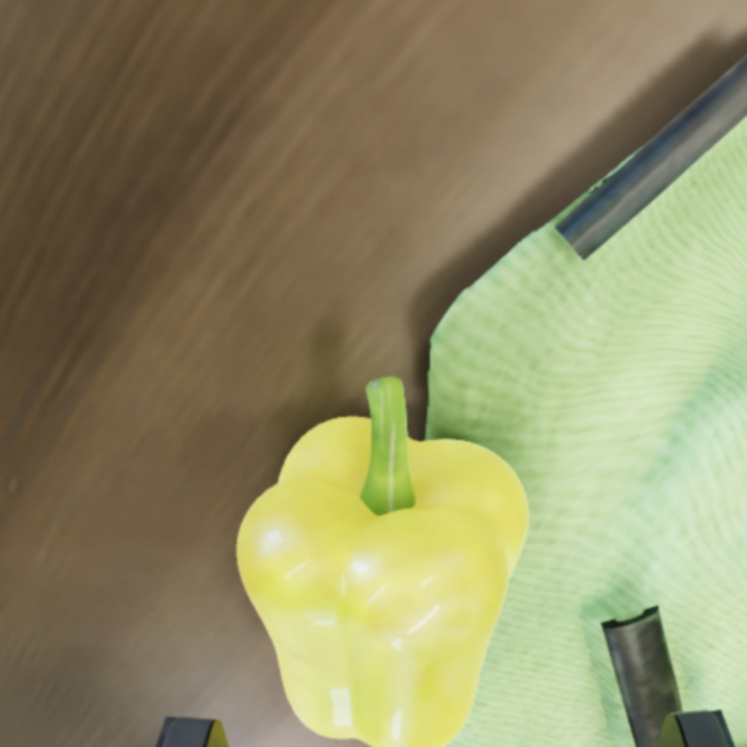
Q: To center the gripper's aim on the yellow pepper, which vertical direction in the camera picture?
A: up
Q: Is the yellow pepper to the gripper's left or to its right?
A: left
